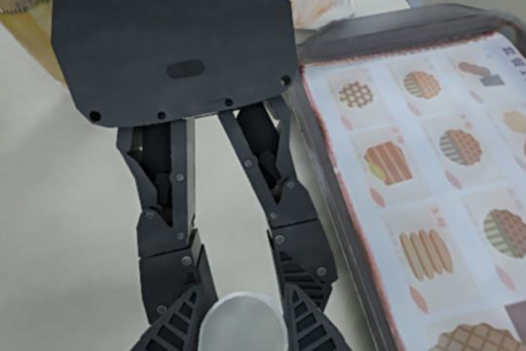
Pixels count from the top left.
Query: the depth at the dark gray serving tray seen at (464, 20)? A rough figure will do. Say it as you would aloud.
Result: Thirty-three centimetres.
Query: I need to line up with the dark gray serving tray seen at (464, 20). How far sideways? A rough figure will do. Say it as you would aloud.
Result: Twenty-four centimetres to the right.
